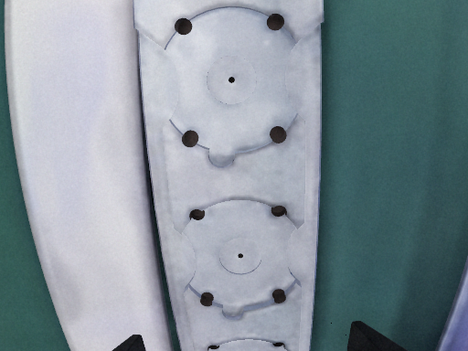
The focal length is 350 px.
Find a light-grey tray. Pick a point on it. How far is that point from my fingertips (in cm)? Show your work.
Where the fingertips would meet: pixel (246, 345), depth ≈ 10.9 cm
Light-grey tray: pixel (239, 122), depth ≈ 8.9 cm
Forward = object depth − fingertip depth = 8.9 − 10.9 = -2.0 cm
Right of the fingertips ≈ -0.1 cm
Down from the fingertips ≈ -6.7 cm
Straight-line distance = √(forward² + right² + down²) = √((-2.0)² + (-0.1)² + (-6.7)²) = 7.0 cm
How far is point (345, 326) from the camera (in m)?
0.130
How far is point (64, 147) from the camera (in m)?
0.097
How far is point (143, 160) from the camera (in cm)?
10.0
